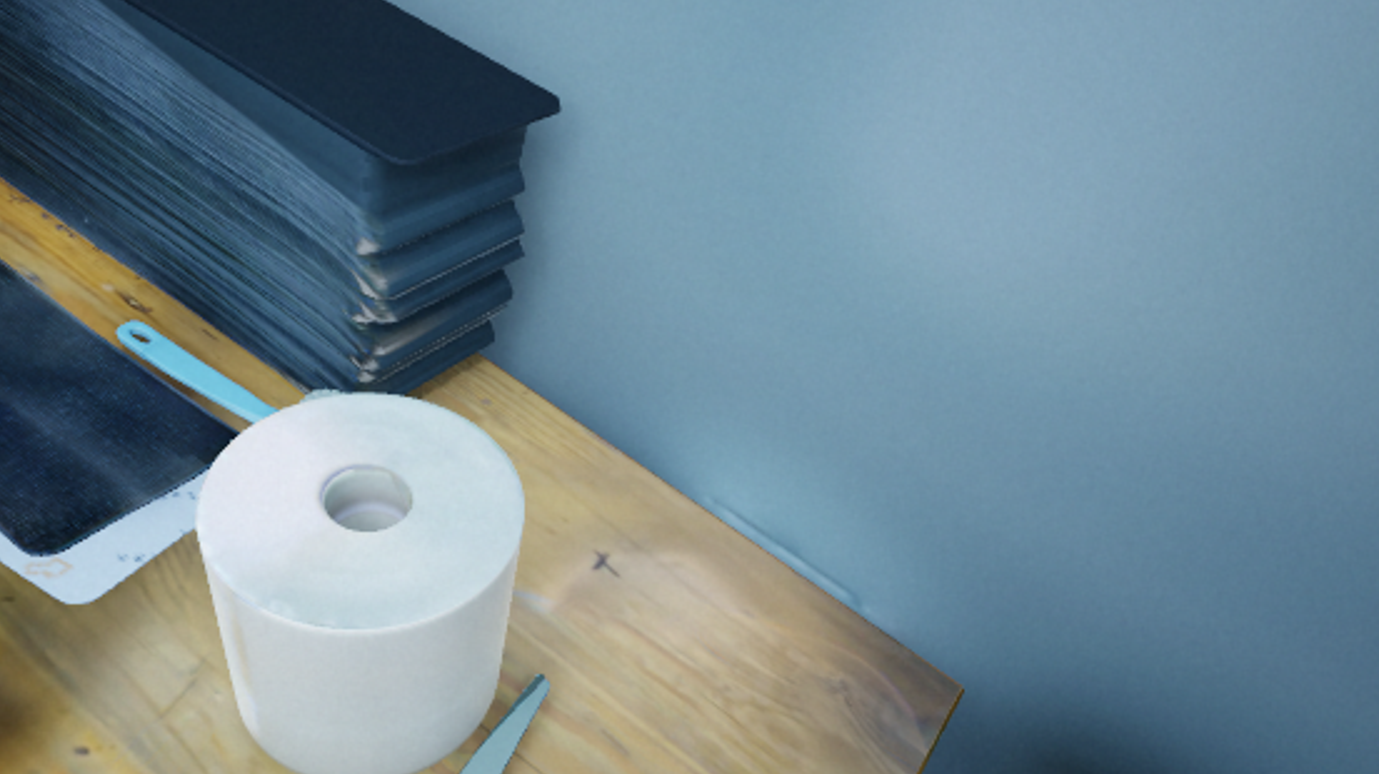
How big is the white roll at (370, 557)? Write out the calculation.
True size ≈ 14.3 cm
Edge pixels: (332, 394), (420, 771)
Size in pixels = sqrt((420 - 332)^2 + (771 - 394)^2) = 387 px
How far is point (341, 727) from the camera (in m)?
0.299
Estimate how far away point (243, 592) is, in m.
0.260
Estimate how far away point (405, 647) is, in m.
0.273
